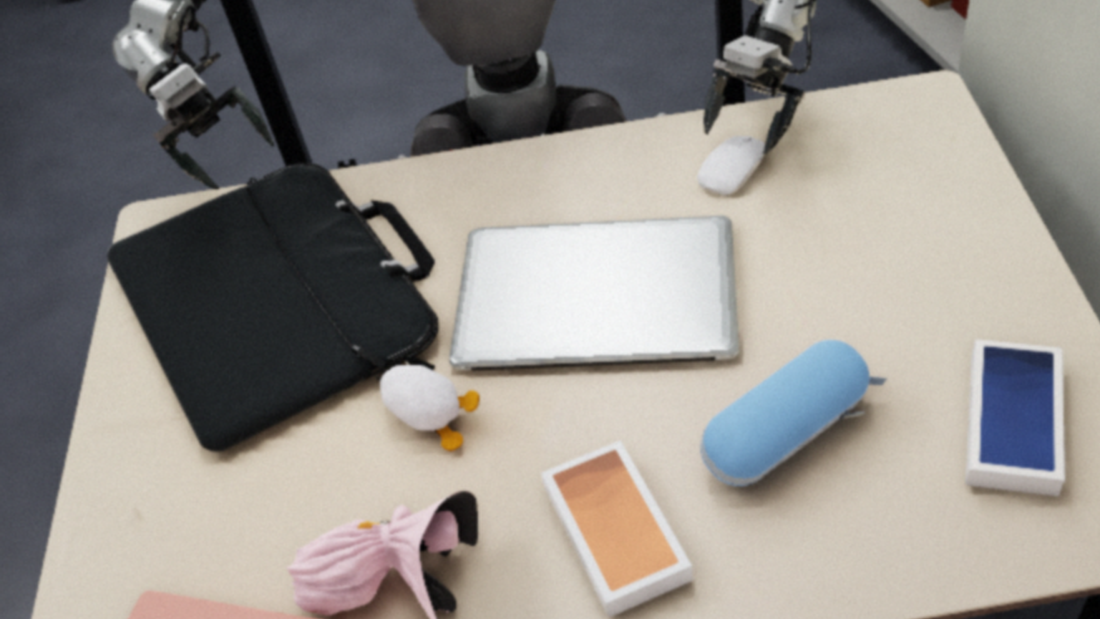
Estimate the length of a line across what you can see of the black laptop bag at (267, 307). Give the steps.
True size ≈ 33.8 cm
Opposite edges: (157, 360), (419, 237)
Size in pixels = √((419 - 157)² + (360 - 237)²) = 289 px
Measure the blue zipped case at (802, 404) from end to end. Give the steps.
True size ≈ 19.9 cm
Opposite edges: (710, 471), (864, 359)
Size in pixels = √((864 - 710)² + (471 - 359)²) = 190 px
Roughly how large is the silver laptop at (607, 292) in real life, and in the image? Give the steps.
True size ≈ 32.3 cm
Opposite edges: (458, 299), (736, 287)
Size in pixels = √((736 - 458)² + (299 - 287)²) = 278 px
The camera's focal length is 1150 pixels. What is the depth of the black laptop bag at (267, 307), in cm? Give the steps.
Depth = focal length · true size / size in pixels = 1150 · 33.8 / 289 = 134.5 cm
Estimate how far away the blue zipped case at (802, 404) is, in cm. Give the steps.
Depth = focal length · true size / size in pixels = 1150 · 19.9 / 190 = 120.4 cm
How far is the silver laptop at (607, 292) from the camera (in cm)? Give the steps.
Depth = focal length · true size / size in pixels = 1150 · 32.3 / 278 = 133.6 cm
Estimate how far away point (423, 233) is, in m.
1.439
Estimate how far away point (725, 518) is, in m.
1.139
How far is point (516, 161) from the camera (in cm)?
151.2
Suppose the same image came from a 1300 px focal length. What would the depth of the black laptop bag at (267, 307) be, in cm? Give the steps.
Depth = focal length · true size / size in pixels = 1300 · 33.8 / 289 = 152.0 cm
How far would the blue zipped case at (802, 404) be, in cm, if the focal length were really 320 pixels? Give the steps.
Depth = focal length · true size / size in pixels = 320 · 19.9 / 190 = 33.5 cm
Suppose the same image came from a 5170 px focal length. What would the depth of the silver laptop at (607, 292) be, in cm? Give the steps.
Depth = focal length · true size / size in pixels = 5170 · 32.3 / 278 = 600.7 cm
